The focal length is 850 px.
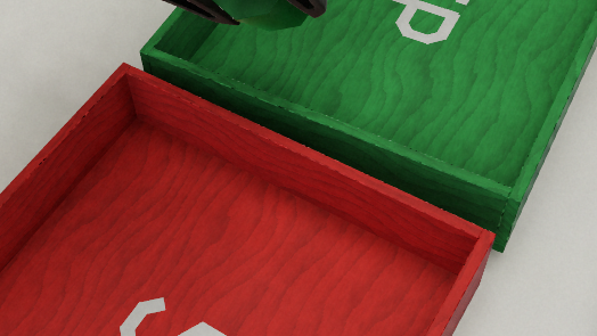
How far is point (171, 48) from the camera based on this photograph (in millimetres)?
326

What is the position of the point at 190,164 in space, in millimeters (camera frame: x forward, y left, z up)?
(314, 40, 1)

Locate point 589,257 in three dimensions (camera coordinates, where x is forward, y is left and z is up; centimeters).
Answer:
(29.7, -9.6, -3.0)

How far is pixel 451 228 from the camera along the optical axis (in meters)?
0.268

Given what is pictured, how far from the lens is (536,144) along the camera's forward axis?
0.933 ft

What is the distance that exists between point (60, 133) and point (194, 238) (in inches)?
2.33

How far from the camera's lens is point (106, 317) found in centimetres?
27.9

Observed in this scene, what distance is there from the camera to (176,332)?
27.6cm

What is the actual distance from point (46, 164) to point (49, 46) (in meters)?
0.092

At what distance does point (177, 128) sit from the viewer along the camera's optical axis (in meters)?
0.316

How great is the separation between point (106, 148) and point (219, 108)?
2.04 inches

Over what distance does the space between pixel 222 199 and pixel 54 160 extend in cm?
6.1

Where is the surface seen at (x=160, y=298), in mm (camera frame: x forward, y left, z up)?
(282, 46, -44)

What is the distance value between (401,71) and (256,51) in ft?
0.192

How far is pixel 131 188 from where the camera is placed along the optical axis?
30.8 cm

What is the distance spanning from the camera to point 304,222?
0.299 metres

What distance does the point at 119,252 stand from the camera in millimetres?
293

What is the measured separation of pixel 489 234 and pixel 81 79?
178 mm
